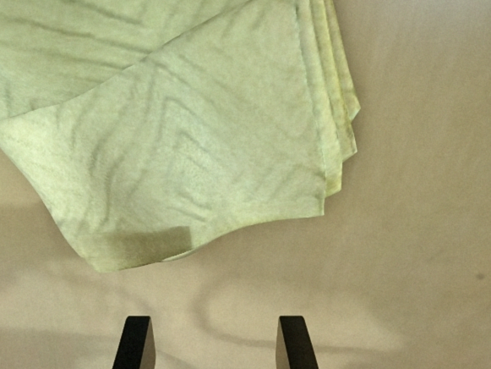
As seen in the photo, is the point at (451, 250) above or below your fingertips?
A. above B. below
A. above
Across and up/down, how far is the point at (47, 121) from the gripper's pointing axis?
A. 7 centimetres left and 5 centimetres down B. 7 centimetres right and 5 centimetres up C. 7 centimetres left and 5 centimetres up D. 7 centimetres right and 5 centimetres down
C. 7 centimetres left and 5 centimetres up
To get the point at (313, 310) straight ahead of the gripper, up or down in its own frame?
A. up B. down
B. down
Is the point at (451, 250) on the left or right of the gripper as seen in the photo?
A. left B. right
B. right
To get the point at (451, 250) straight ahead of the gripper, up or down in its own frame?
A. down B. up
A. down
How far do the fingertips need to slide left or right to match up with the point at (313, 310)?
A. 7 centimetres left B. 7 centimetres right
B. 7 centimetres right
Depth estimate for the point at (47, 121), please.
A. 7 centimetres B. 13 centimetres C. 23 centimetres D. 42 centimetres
B. 13 centimetres
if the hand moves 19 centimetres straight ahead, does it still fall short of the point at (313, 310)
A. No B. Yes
A. No
